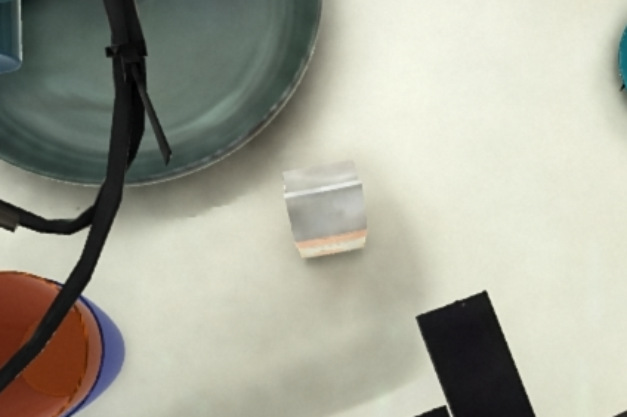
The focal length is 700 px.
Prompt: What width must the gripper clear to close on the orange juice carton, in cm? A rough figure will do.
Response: approximately 4 centimetres

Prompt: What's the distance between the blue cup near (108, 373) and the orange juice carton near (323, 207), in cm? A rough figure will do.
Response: approximately 14 centimetres

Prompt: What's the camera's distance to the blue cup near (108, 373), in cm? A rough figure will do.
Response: approximately 37 centimetres

